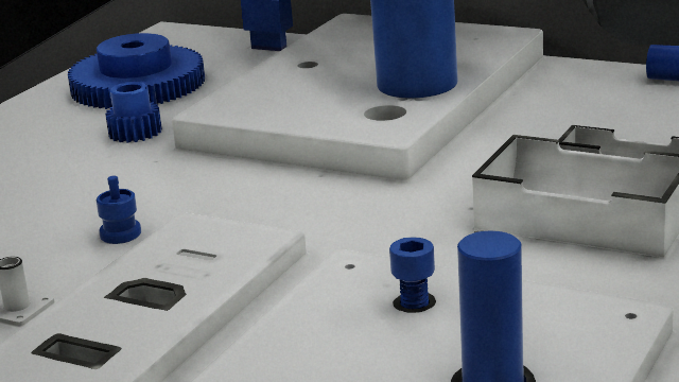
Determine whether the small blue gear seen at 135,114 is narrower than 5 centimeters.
yep
